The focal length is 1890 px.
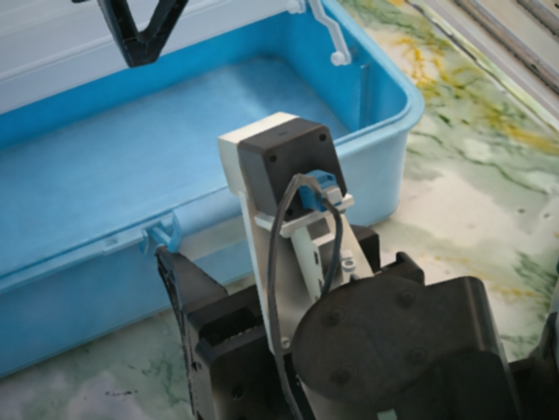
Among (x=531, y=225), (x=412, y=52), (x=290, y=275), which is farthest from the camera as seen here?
(x=412, y=52)

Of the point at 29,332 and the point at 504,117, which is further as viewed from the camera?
the point at 504,117

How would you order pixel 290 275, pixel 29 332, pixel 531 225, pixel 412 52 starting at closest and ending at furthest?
pixel 290 275
pixel 29 332
pixel 531 225
pixel 412 52

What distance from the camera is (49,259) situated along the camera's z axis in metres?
0.84

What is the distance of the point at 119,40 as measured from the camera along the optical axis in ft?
2.61

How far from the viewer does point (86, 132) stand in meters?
1.00

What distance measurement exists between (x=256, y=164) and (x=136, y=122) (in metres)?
0.29

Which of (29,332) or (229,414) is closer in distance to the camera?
(229,414)

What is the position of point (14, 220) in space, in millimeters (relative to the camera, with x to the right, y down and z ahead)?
(-134, 5, 956)

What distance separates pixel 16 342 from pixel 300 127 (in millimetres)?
215

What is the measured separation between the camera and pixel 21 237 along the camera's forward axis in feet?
3.11

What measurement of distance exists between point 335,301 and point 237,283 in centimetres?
25.4

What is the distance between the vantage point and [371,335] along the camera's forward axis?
0.66 metres

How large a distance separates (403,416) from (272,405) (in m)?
0.13

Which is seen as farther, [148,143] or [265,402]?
[148,143]

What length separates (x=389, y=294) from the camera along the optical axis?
67.5 cm

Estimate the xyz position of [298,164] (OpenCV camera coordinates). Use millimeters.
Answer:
(7, -17, 722)

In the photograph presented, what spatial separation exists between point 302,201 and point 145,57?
12.5 centimetres

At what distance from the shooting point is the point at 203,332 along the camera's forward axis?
76.6 cm

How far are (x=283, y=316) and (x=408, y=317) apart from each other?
100mm

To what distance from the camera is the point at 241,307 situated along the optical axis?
0.77 metres

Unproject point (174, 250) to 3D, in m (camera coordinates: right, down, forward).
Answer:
(-0.046, 0.018, 0.831)

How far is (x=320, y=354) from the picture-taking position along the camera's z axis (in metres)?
0.66
